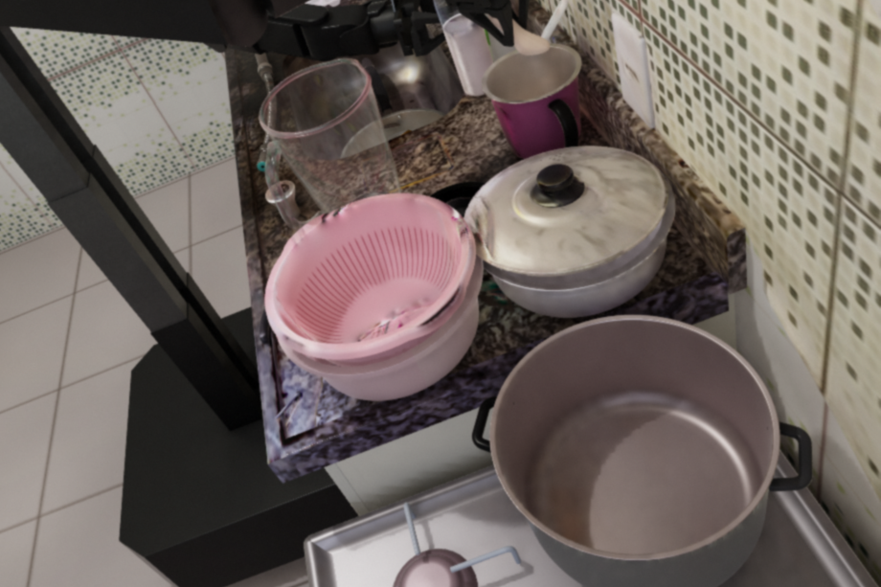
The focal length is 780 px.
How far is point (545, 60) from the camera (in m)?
1.026
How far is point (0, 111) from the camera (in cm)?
119.2
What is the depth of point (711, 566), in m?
0.627
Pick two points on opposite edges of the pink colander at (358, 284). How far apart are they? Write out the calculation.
True span ≈ 22.5 cm
Opposite edges: (268, 321), (474, 239)
Span in pixels = √((474 − 268)² + (321 − 239)²) = 222 px
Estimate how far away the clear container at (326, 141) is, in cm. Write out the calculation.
True span ≈ 14.0 cm
Opposite edges: (266, 158), (383, 126)
Span in pixels = √((383 − 266)² + (158 − 126)²) = 121 px
Distance = focal length × true span / span in pixels = 780 × 14.0 / 121 = 90.2 cm
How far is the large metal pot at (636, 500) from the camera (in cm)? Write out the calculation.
True span ≈ 23.9 cm
Opposite edges: (538, 539), (750, 365)
Span in pixels = √((750 − 538)² + (539 − 365)²) = 274 px
Distance = focal length × true span / span in pixels = 780 × 23.9 / 274 = 68.0 cm
